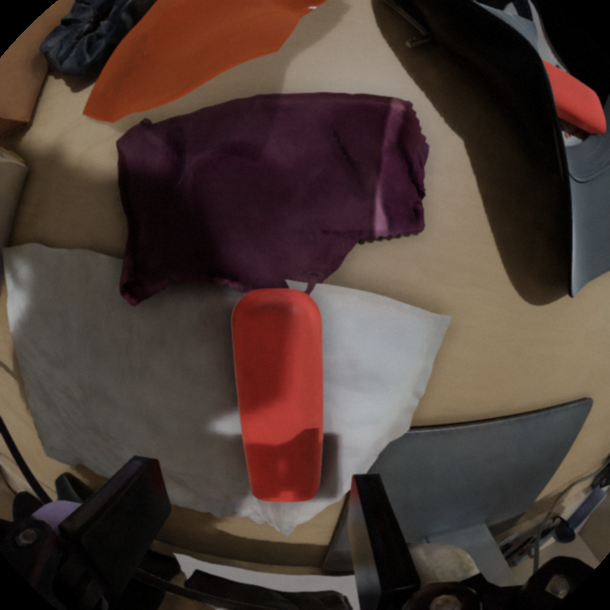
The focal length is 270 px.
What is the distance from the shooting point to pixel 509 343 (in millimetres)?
127

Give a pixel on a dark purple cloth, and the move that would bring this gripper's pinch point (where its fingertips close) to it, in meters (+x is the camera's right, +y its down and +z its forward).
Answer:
(219, 165), offset (-0.017, -0.106, 0.024)

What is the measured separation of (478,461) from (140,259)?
232mm

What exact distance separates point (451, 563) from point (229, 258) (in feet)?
0.378

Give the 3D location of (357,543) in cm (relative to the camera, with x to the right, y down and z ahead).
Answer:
(1.2, 5.4, 4.3)

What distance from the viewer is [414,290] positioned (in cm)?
11.8

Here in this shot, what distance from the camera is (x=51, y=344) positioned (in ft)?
0.388

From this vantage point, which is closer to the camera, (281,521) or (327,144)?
(327,144)

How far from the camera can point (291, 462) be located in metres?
0.113

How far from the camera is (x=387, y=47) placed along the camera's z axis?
3.48 inches

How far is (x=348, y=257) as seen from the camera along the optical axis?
4.50 inches

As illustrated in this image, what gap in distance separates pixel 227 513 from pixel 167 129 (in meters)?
0.235

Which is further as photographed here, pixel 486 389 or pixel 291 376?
pixel 486 389

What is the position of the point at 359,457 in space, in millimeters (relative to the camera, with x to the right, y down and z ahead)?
(29, 81, 126)

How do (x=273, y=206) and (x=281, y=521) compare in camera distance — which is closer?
(x=273, y=206)

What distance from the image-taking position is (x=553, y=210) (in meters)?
0.109

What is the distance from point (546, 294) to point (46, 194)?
12.23 inches

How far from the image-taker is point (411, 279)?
0.117 m
